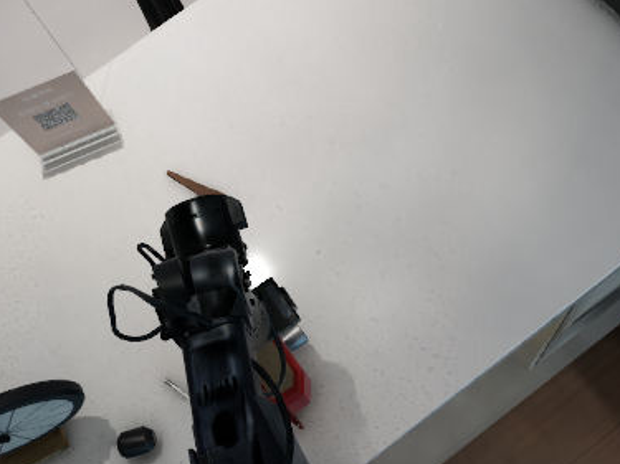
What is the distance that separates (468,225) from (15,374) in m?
0.561

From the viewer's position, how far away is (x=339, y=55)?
1.256 m

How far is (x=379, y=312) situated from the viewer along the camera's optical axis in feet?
3.784

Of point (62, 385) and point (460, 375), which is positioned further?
point (460, 375)

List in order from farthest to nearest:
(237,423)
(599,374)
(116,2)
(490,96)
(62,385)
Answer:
(116,2)
(599,374)
(490,96)
(62,385)
(237,423)

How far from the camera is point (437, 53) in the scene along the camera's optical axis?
1241mm

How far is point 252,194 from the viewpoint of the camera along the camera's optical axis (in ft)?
3.984

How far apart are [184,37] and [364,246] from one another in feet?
1.209

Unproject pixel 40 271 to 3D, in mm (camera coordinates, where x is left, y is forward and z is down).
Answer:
(325, 1216, 48)

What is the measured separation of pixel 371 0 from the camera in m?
1.273

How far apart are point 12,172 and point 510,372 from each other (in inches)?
43.18

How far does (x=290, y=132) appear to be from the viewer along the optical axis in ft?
4.043

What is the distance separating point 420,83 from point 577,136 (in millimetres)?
203

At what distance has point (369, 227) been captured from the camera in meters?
1.185

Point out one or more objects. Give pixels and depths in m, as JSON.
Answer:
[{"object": "card sign", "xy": [73, 131], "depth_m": 1.230}, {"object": "knob", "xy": [147, 440], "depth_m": 1.113}]

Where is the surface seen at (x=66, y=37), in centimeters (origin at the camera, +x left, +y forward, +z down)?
(55.4, 229.1, -44.5)

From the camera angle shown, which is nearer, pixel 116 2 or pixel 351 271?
pixel 351 271

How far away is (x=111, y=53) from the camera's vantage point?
2.265 m
